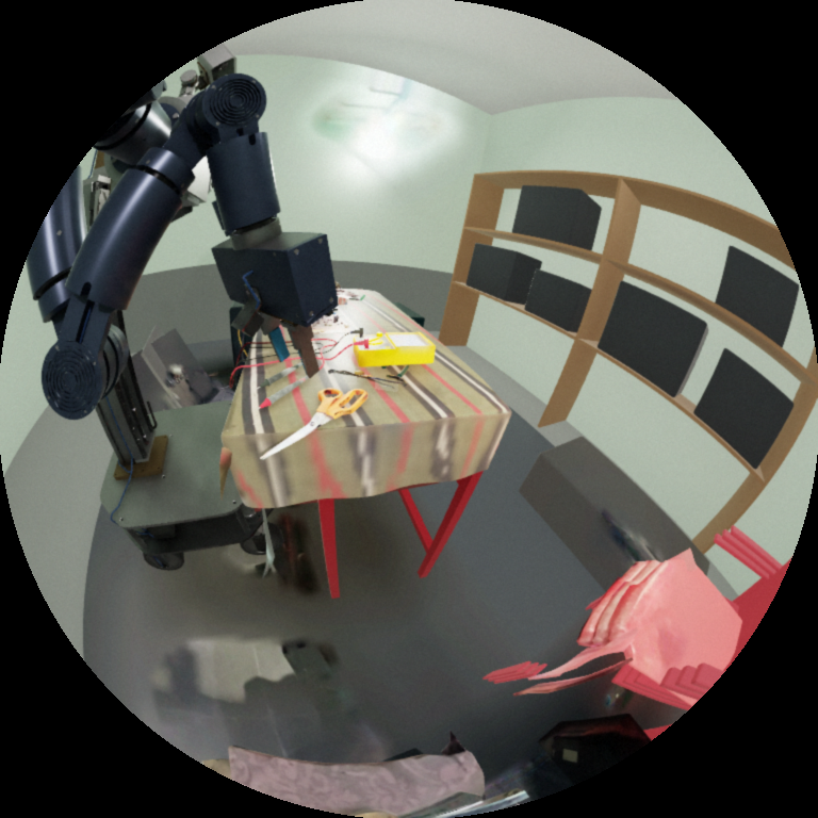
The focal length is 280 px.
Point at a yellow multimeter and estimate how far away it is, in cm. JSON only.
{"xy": [389, 349], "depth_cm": 53.3}
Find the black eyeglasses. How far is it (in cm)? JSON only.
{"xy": [337, 376], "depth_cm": 47.8}
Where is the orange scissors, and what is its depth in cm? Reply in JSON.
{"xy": [327, 407], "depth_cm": 40.3}
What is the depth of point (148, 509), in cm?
49.1
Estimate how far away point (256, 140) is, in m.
0.13
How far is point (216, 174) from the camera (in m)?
0.14
